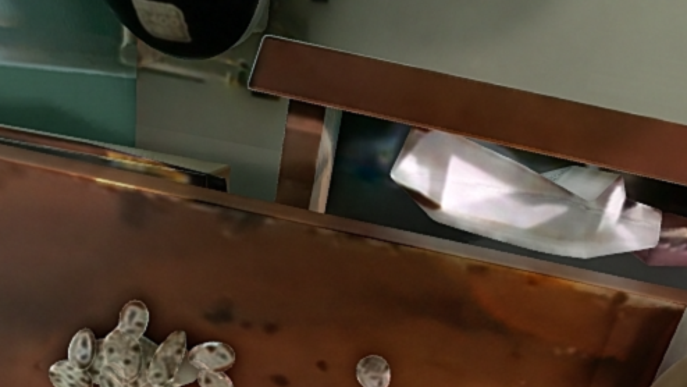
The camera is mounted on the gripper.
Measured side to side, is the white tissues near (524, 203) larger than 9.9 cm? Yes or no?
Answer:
No.
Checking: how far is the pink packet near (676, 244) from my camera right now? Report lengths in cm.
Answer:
26.4 cm.
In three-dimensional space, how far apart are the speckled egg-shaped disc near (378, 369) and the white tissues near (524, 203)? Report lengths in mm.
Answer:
124 mm.
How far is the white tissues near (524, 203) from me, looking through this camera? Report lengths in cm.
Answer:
24.0 cm.
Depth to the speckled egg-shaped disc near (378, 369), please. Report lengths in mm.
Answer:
181 mm.
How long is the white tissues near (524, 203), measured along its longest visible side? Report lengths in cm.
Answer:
15.9 cm.
